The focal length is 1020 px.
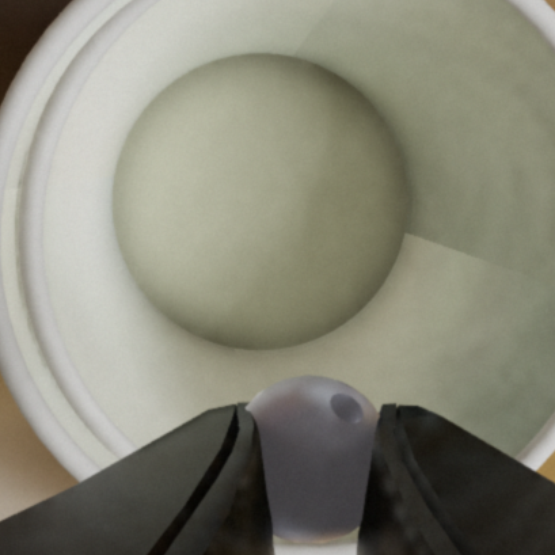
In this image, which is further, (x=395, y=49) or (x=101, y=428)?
(x=395, y=49)

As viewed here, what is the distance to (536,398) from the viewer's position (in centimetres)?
12.1

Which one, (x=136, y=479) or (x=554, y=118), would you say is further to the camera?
(x=554, y=118)

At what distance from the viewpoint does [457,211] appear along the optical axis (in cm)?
15.8

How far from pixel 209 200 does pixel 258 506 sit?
0.121 metres

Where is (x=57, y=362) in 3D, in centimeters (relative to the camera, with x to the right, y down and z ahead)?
(-2.5, 1.0, 11.5)

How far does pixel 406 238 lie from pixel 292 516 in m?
0.118

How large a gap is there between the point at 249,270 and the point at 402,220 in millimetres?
28

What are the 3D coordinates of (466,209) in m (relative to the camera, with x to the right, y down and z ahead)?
(0.029, -0.010, 0.154)

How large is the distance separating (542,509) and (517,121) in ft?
0.304

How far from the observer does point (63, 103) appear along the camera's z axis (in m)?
0.111

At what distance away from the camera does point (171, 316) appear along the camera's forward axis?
0.178m

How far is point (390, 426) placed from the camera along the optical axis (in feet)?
0.209

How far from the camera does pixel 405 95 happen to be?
0.159 meters

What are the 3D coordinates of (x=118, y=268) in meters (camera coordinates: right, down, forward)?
(-0.026, -0.002, 0.170)

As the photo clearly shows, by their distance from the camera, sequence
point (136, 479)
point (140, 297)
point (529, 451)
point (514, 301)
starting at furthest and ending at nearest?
1. point (140, 297)
2. point (514, 301)
3. point (529, 451)
4. point (136, 479)

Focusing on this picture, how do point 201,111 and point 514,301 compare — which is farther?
point 201,111

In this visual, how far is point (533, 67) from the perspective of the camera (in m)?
0.117

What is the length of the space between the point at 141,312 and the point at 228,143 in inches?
1.28

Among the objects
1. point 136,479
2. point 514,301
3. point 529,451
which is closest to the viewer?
point 136,479

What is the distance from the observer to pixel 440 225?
165 mm

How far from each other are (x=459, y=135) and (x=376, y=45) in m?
0.018

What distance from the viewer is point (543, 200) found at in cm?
13.0
